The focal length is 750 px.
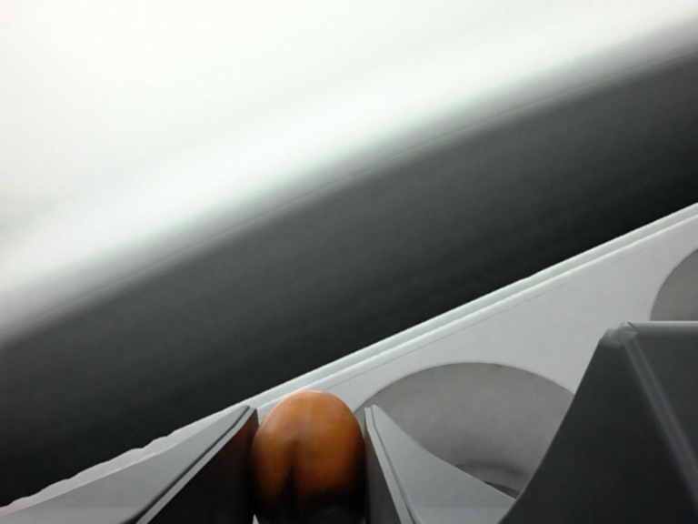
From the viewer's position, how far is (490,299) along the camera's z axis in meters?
0.267

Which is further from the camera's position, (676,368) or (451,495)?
(451,495)

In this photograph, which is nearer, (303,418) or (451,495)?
(451,495)

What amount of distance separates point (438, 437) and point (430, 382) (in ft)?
0.162

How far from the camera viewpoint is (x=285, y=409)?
0.391 feet

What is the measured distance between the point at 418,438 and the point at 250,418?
0.177 m

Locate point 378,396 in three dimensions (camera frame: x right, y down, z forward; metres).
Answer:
(0.010, 0.044, 0.244)

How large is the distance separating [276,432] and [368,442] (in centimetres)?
1.6

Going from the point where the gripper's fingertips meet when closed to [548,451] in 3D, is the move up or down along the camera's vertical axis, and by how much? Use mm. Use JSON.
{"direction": "up", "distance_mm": 22}

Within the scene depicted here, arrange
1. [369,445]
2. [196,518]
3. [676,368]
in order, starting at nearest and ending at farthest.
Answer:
[676,368] → [196,518] → [369,445]

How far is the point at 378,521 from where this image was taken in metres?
0.094

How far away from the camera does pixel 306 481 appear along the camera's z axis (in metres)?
0.111

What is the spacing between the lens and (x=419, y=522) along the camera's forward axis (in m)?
0.063

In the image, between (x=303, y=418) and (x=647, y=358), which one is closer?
(x=647, y=358)

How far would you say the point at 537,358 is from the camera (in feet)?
0.785

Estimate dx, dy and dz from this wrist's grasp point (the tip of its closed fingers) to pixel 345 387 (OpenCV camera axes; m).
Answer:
(0.007, 0.012, 0.112)

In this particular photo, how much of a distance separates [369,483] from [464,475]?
0.032m

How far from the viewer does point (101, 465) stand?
255 millimetres

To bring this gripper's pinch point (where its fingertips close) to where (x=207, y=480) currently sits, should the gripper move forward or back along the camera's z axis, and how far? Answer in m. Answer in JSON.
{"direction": "back", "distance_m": 0.043}

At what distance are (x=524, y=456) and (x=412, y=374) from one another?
0.083 metres

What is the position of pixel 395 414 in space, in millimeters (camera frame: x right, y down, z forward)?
(16, 53, 261)

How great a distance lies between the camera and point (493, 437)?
0.957 feet

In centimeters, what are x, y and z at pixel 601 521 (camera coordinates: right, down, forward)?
(0.7, 0.7, 2.1)

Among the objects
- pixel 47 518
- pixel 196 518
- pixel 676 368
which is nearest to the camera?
pixel 676 368

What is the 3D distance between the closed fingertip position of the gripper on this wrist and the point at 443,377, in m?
0.125

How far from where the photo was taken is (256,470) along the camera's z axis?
0.380 ft
